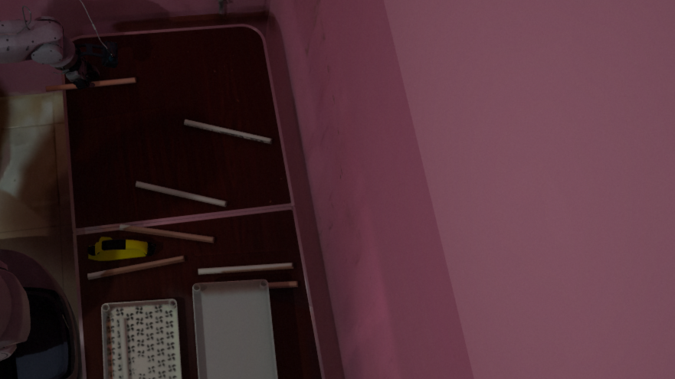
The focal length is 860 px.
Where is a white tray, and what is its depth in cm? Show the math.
Position in the image: (218, 313)
Opposite edges: (196, 350), (274, 344)
Apparent size = sqrt((274 - 196)^2 + (350 - 344)^2) = 78 px
Physical size: about 18.3 cm
Depth = focal length * physical size / apparent size = 860 * 18.3 / 78 = 201.8 cm
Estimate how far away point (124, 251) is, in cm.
216.0
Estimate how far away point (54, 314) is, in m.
2.51
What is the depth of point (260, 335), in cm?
204.6
